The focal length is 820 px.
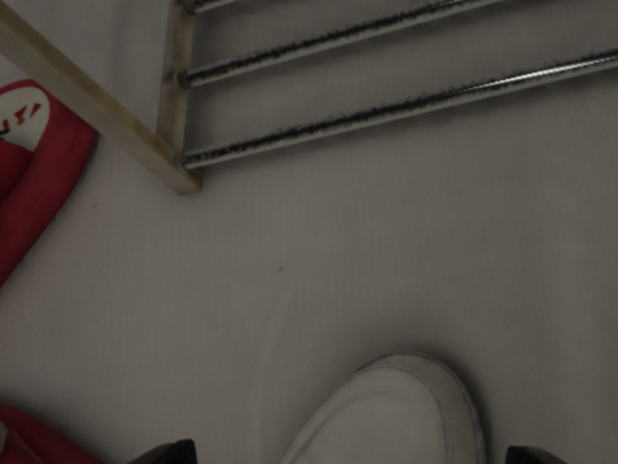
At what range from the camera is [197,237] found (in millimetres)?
476

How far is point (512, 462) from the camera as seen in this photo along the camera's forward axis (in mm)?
99

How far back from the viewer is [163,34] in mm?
563

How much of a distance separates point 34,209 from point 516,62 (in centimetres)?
30.4

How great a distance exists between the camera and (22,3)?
0.651 meters

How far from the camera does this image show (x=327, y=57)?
0.490 metres

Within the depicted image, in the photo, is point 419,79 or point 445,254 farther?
point 419,79

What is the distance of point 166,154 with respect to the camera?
0.460 meters

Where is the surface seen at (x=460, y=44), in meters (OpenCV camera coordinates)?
(0.084, -0.104, 0.451)

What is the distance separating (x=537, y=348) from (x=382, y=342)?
0.247 feet

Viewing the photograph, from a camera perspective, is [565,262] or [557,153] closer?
[565,262]

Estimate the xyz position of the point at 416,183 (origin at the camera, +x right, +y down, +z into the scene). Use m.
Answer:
(0.057, -0.025, 0.426)

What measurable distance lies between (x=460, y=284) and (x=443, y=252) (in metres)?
0.020

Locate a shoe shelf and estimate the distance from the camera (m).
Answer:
[14,42], 0.371 m

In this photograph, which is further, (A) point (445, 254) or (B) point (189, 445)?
(A) point (445, 254)

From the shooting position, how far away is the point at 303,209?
1.481 feet

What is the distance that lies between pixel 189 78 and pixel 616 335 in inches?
11.16

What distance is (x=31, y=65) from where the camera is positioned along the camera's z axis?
0.385 metres
